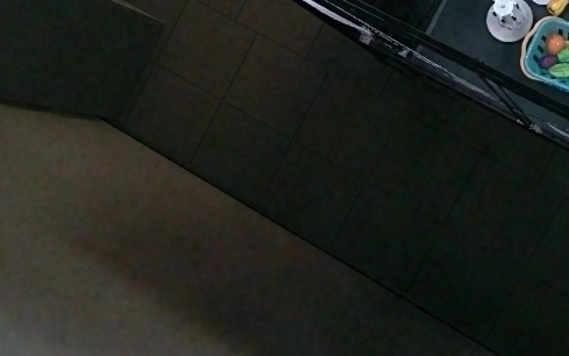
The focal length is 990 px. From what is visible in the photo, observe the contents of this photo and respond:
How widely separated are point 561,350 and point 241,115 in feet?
5.064

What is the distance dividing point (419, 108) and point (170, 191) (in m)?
1.034

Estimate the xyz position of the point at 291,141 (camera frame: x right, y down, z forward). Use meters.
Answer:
(0.028, -0.147, 3.965)

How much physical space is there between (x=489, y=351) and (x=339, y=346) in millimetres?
1128

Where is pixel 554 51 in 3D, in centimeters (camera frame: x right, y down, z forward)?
(79.3, -37.1, 286.8)

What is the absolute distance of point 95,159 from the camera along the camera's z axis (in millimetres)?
3324

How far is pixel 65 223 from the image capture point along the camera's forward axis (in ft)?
8.033

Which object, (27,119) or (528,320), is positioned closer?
(27,119)

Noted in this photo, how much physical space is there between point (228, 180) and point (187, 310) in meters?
1.783

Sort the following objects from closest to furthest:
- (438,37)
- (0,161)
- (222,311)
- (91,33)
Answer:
1. (222,311)
2. (0,161)
3. (438,37)
4. (91,33)

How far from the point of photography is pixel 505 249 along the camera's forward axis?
12.102ft

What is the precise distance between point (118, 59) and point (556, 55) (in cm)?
178.5

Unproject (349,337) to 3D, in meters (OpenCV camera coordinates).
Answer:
(0.182, 0.446, 2.774)

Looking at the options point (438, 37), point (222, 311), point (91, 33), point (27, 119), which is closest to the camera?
point (222, 311)

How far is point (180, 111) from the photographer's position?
4.120m

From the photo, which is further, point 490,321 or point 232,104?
point 232,104

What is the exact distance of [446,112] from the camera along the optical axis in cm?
377.4

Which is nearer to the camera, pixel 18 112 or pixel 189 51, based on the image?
pixel 18 112

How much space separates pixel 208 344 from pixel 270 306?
21.88 inches

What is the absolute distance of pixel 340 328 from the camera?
282.1 centimetres

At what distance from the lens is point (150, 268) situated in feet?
8.047

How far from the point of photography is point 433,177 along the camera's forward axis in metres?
3.782

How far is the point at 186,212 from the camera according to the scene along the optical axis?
325.9 centimetres
